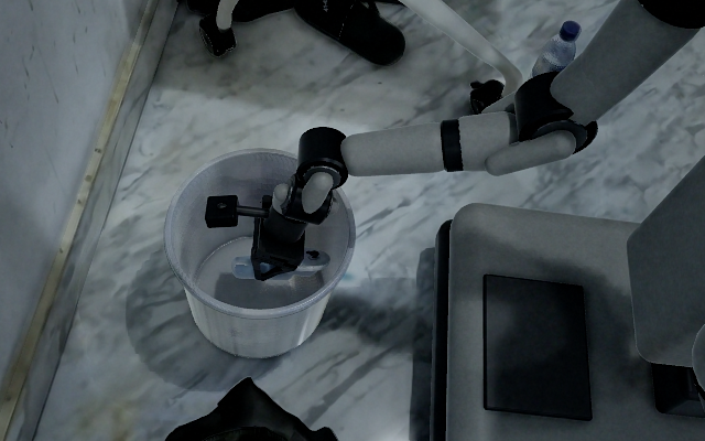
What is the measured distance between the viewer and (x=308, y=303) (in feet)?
3.49

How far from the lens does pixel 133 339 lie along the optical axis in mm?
1258

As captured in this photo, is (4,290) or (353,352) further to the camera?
(353,352)

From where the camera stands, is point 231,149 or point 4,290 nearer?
point 4,290

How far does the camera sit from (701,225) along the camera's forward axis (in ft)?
2.63

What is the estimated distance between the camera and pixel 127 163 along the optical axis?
1.41 meters

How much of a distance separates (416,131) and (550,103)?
16.1 cm

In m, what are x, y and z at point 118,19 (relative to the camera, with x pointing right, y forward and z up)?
(-0.382, 1.302, 0.328)

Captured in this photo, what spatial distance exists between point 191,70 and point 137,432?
0.69 m

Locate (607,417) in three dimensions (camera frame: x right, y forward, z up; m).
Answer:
(0.346, 1.081, -0.267)

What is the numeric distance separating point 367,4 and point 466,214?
631 mm

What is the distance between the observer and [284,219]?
1.06 metres

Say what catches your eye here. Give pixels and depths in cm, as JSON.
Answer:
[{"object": "black slipper", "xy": [364, 24], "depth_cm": 160.3}]

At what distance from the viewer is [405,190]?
1448 millimetres

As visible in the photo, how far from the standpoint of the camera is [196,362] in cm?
125.2

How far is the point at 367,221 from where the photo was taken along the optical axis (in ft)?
4.62

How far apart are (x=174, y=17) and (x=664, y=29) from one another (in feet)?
3.49

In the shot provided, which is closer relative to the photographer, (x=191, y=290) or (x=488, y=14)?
(x=191, y=290)
